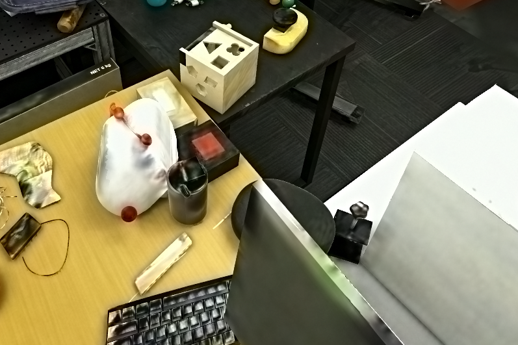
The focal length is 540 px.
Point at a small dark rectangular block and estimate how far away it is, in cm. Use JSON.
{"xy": [13, 240], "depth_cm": 110.3}
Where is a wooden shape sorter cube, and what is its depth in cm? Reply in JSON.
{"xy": [205, 67], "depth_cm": 128.9}
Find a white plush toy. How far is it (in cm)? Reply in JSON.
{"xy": [129, 138], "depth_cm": 104.2}
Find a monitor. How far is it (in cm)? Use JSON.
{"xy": [299, 327], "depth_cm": 66.2}
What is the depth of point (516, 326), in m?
0.875
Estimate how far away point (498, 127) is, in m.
0.900
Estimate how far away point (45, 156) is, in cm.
124.9
